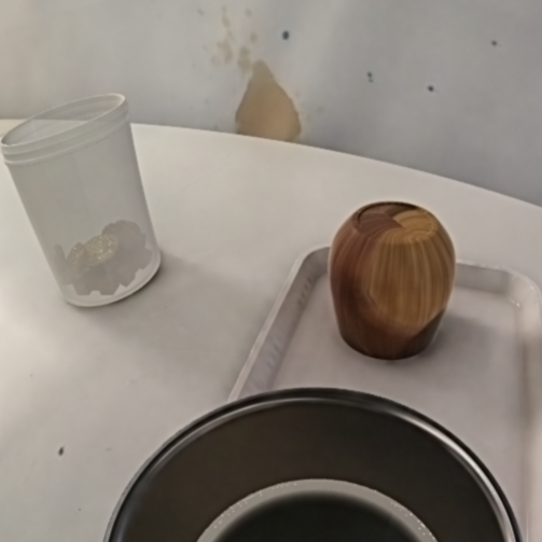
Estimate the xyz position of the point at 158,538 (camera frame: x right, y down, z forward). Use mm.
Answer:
(-29, 64, 102)

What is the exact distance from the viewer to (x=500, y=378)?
0.850ft

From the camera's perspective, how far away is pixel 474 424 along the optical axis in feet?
0.77

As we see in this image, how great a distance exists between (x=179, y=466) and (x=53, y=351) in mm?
260

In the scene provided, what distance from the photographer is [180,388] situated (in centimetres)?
28.4

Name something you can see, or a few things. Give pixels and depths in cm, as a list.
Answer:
- plastic cup [105, 238]: 33.3 cm
- brown wooden cup [413, 267]: 24.0 cm

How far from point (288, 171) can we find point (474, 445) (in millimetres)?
373

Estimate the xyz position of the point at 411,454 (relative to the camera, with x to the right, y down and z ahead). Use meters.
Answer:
(0.035, 0.045, 0.108)

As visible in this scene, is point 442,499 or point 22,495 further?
point 22,495

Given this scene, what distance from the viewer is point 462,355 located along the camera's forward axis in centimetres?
27.8

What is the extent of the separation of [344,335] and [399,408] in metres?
0.18

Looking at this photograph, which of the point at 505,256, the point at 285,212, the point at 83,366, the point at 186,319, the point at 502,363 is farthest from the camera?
the point at 285,212

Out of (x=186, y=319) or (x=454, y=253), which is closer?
(x=454, y=253)

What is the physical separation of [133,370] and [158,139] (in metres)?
0.46

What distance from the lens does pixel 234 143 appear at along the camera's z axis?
2.022ft

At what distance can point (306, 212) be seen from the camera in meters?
0.44

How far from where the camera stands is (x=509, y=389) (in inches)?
9.90

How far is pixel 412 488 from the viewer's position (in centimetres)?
11.3
